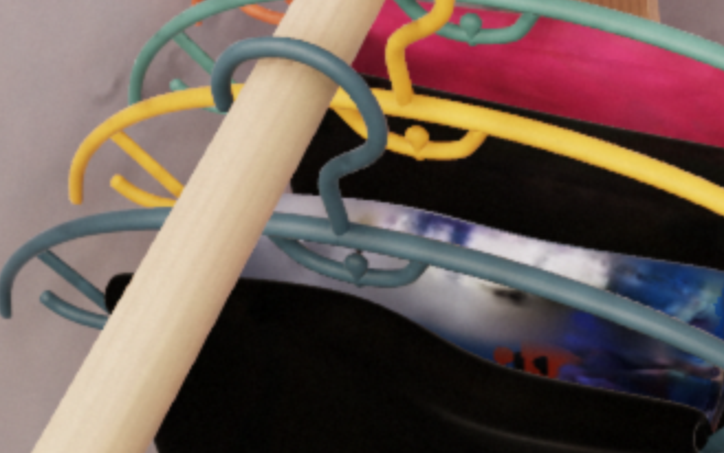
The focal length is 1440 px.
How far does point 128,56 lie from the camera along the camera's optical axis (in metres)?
0.73

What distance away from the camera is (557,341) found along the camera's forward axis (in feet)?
1.89

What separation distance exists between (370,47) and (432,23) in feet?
0.68

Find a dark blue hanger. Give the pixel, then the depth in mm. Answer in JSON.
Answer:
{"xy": [560, 284], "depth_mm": 467}

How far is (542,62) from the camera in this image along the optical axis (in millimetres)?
645

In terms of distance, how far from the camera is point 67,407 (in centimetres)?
36.5

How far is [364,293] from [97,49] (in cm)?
20.5

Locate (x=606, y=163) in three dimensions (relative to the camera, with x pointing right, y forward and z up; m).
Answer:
(0.085, 0.500, 0.022)

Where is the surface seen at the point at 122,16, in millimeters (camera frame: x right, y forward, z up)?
(-120, 722, 105)

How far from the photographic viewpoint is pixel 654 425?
0.49 meters

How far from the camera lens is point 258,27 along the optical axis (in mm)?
797

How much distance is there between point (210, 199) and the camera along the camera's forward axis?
1.317 feet

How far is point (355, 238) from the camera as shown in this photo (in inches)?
19.19
